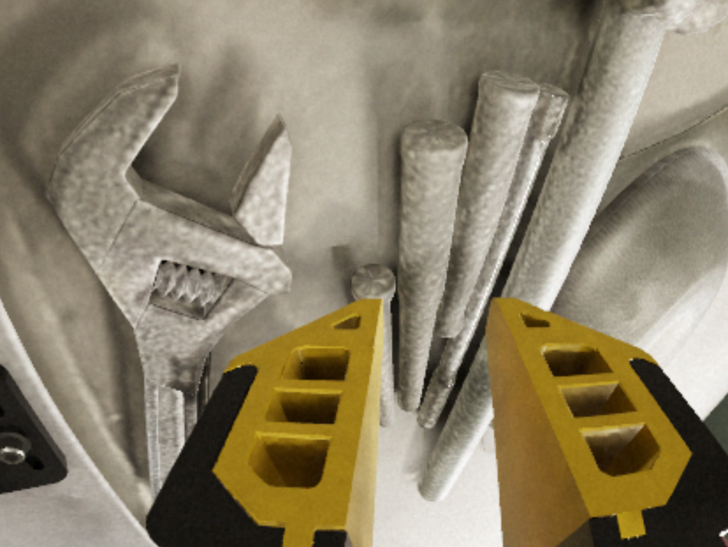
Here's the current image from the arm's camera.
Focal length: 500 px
Q1. What is the forward (approach-axis) distance from the jaw tips to the silver adjustable wrench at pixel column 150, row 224?
A1. approximately 1.2 centimetres

Q2. Is my end effector aligned on the silver adjustable wrench inside 3 centimetres? Write 1 for yes and 0 for no.
A2. 0

Q3. Would you say the spot at pixel column 649, row 171 is left or right of the gripper?
A3. right

Q4. how far till the fingertips are even with the tapered steel punch seen at column 426, row 224
A4. approximately 4.5 centimetres

